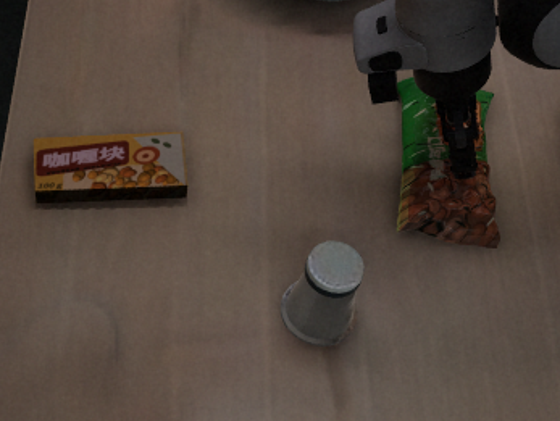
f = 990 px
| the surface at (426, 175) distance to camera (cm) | 105 |
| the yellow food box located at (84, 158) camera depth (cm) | 100 |
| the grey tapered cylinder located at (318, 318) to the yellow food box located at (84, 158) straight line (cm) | 29 |
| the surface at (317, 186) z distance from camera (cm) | 105 |
